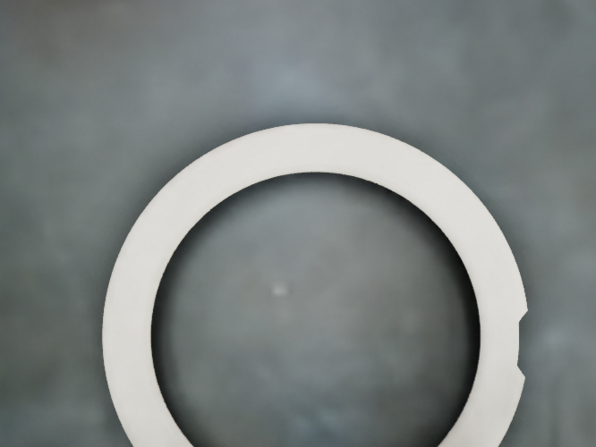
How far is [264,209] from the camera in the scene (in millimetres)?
131

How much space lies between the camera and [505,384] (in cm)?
11.8

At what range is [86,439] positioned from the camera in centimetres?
12.8

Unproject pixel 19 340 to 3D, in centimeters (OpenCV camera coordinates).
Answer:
(-6.1, 2.5, 12.9)

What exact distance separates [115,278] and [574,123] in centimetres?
10.2

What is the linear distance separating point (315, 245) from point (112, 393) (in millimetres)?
52

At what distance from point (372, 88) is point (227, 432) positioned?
0.081m

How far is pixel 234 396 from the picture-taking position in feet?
0.421

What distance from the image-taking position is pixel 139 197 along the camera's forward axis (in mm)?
131

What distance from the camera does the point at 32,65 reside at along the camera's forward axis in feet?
0.434

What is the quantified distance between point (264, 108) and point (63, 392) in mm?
76

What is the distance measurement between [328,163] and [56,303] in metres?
0.066

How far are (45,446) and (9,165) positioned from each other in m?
0.062

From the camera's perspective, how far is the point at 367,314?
0.425 ft

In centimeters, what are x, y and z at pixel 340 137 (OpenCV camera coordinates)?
(0.8, -1.7, 12.1)

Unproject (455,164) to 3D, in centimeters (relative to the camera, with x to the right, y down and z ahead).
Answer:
(3.4, -1.3, 13.1)

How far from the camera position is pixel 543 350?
0.129 meters

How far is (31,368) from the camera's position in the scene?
0.129 meters
